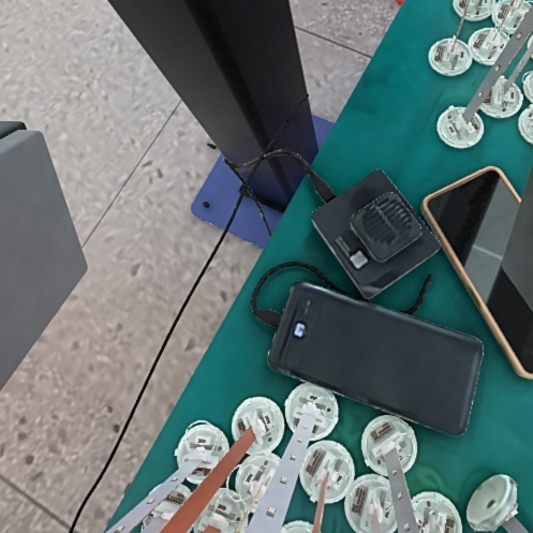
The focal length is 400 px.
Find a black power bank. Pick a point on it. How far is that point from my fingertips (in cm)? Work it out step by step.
Where the fingertips would meet: at (299, 205), depth ≈ 7.0 cm
Black power bank: at (389, 363), depth ≈ 31.0 cm
Ahead = object depth − fingertip depth = 31.0 − 7.0 = 24.0 cm
Right of the fingertips ≈ 5.7 cm
Down from the fingertips ≈ 11.4 cm
Total distance = √(ahead² + right² + down²) = √(24.0² + 5.7² + 11.4²) = 27.2 cm
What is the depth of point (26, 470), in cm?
100.9
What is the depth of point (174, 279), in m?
1.113
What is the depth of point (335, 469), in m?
0.308
